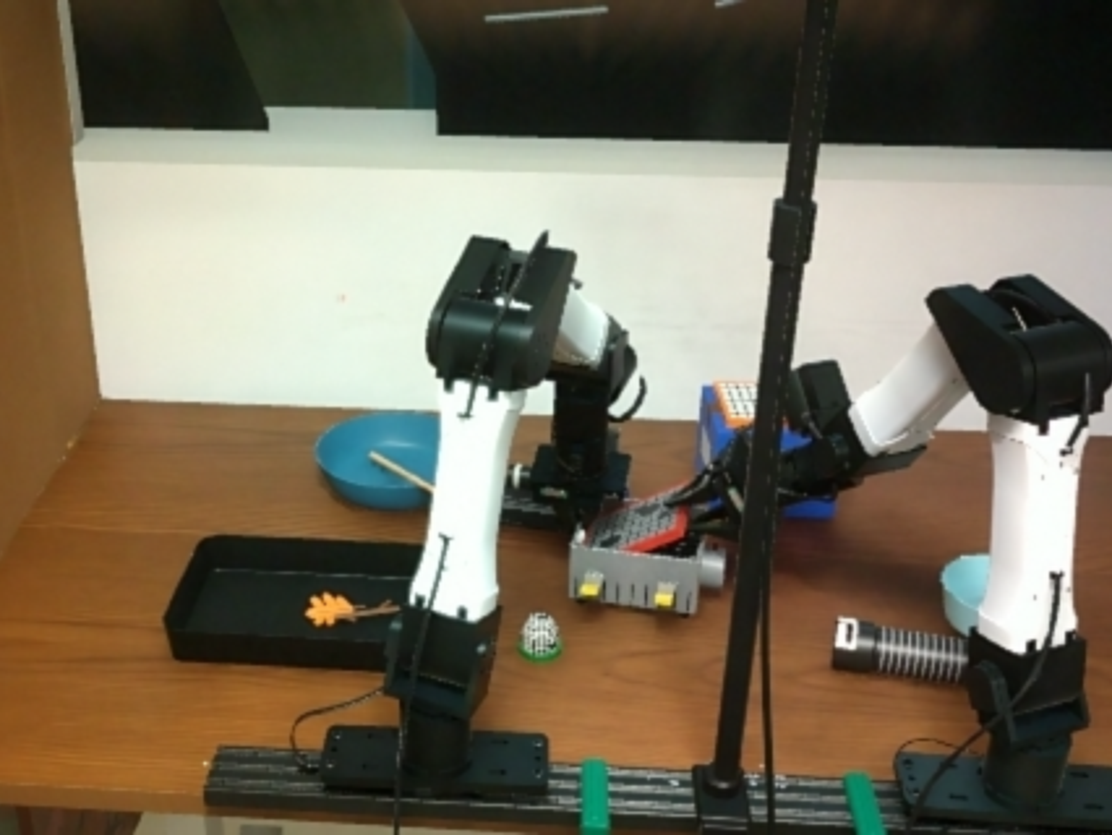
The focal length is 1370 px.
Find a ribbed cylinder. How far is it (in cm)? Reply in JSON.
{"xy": [878, 653], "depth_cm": 135.5}
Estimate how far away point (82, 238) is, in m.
1.843
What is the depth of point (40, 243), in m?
1.680
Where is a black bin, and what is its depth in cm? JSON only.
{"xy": [259, 591], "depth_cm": 150.8}
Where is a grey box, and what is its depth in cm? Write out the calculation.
Position in the image: (661, 580)
Opposite edges: (569, 567), (722, 577)
Span in the image = sqrt((722 - 569)^2 + (577 - 567)^2) = 153 px
True span ≈ 16.5 cm
Depth = focal length * true span / span in the image = 1370 * 16.5 / 153 = 147.7 cm
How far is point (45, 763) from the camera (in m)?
1.264
